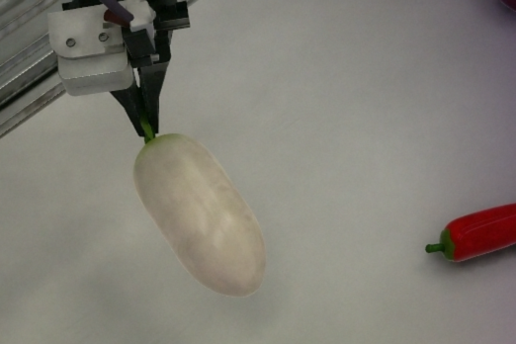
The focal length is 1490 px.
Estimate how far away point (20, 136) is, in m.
1.17
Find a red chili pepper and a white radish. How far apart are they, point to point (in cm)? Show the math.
Red chili pepper: pixel (502, 218), depth ~ 107.8 cm
White radish: pixel (186, 193), depth ~ 97.0 cm
Offset across the image ~ 23.4 cm
Depth offset = 107.8 - 97.0 = 10.8 cm
Total distance = sqrt(offset across the image**2 + depth offset**2) = sqrt(23.4**2 + 10.8**2) = 25.8 cm
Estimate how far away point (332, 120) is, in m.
1.17
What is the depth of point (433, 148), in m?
1.15
